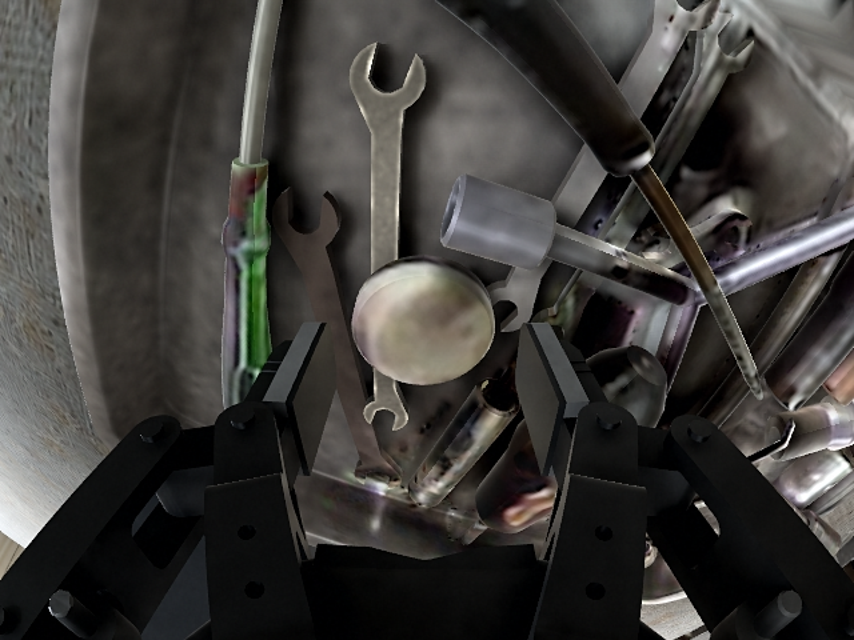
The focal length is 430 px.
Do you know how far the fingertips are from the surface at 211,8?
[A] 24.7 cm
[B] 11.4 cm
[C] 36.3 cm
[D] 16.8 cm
B
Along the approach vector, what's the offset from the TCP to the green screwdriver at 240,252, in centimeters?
0.9 cm.
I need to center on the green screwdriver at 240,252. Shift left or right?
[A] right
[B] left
B
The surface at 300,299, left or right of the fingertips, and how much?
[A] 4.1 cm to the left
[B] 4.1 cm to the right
A
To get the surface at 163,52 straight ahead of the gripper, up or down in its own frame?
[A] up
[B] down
A
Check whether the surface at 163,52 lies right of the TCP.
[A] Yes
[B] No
B
